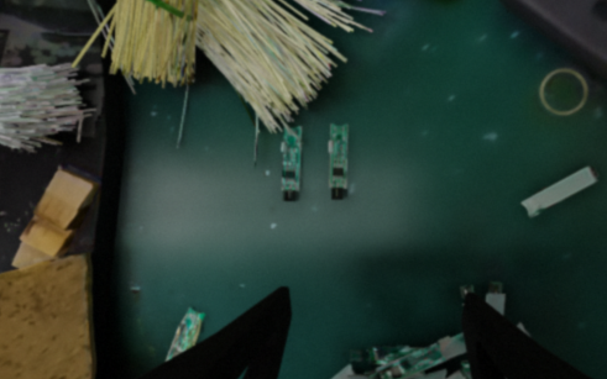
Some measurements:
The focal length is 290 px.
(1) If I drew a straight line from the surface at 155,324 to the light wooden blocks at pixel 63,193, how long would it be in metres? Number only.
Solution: 0.074
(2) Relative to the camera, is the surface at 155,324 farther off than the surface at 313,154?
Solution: Yes.
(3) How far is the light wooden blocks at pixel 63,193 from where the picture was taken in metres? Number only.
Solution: 0.161
